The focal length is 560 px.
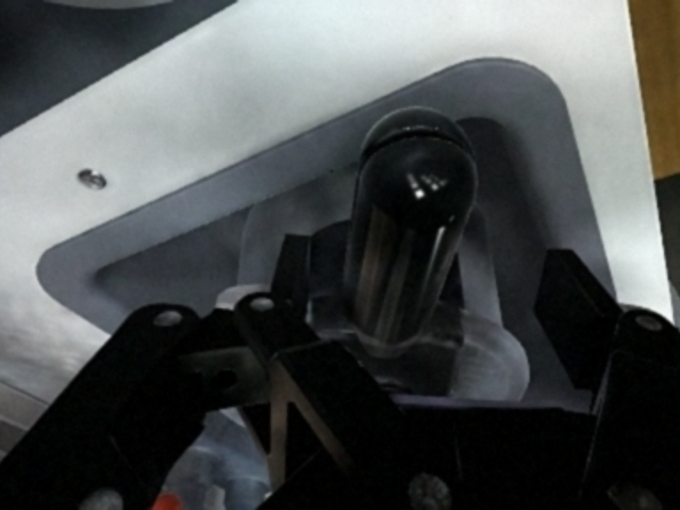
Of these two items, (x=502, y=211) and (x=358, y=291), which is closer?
(x=358, y=291)

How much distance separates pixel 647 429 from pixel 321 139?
0.10m

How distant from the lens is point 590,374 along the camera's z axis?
0.422 ft

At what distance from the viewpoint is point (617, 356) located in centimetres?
9.7

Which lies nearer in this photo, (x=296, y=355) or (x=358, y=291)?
(x=296, y=355)

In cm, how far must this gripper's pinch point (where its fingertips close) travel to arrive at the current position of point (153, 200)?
8.4

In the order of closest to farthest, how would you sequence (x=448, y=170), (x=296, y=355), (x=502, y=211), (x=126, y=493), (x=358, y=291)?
(x=126, y=493)
(x=296, y=355)
(x=448, y=170)
(x=358, y=291)
(x=502, y=211)

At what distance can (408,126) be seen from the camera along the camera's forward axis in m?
0.13

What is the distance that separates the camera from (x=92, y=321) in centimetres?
22.0

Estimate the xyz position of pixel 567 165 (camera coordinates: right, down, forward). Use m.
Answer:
(0.065, -0.026, 0.159)

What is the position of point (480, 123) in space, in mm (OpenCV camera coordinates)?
(60, -56, 235)

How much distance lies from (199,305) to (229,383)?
14.9 cm

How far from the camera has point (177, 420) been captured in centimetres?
11.5

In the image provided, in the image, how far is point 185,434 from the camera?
0.11 m

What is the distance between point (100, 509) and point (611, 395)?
75 millimetres

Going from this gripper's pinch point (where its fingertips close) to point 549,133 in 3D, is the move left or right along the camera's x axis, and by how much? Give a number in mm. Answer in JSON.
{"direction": "right", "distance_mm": 33}

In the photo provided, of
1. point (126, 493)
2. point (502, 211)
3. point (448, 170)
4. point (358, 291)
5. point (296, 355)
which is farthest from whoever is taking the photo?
point (502, 211)

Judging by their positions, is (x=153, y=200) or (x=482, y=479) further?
(x=153, y=200)

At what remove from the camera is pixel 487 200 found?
0.883ft

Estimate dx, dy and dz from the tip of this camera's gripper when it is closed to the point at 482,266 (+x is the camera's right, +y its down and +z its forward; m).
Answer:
(0.034, 0.002, 0.057)

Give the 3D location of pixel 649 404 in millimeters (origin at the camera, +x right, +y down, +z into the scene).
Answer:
(48, 23, 85)

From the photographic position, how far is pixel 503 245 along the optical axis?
0.962 ft

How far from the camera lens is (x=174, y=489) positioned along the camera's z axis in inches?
10.07

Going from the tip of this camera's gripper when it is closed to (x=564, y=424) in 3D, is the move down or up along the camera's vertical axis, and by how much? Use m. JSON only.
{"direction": "down", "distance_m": 0.025}

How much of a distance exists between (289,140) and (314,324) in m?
0.06

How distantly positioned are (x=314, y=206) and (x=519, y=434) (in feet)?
0.48
